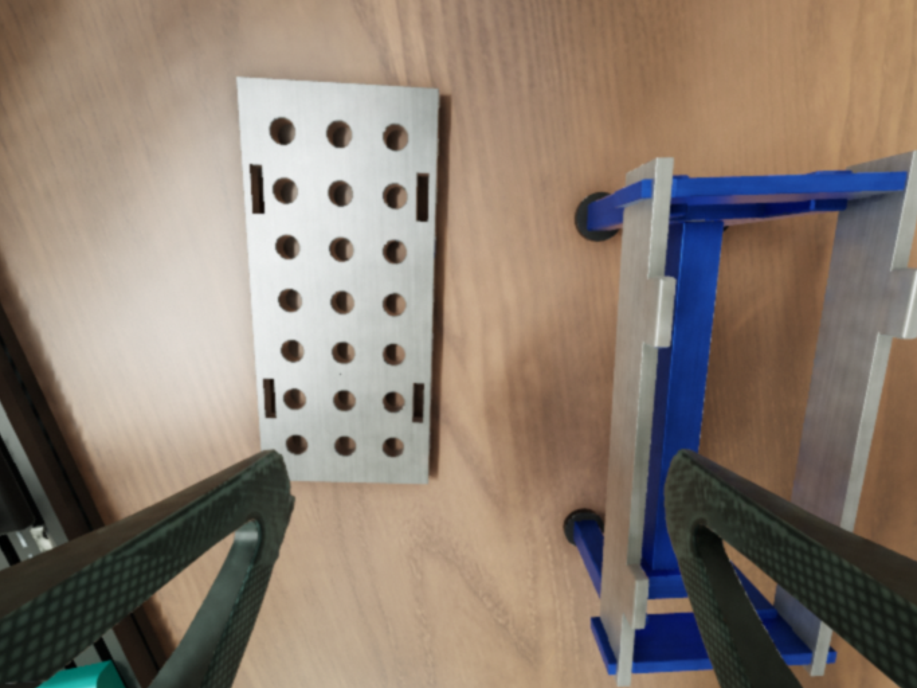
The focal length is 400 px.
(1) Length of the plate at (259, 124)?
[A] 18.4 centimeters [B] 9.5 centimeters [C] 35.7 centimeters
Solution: [A]
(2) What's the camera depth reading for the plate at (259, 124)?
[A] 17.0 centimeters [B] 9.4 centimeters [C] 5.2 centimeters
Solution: [A]
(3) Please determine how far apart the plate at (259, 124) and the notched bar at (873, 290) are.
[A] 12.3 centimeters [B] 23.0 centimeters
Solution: [B]
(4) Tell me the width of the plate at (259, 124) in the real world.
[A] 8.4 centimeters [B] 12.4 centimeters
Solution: [A]
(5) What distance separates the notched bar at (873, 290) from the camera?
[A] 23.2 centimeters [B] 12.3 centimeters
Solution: [B]
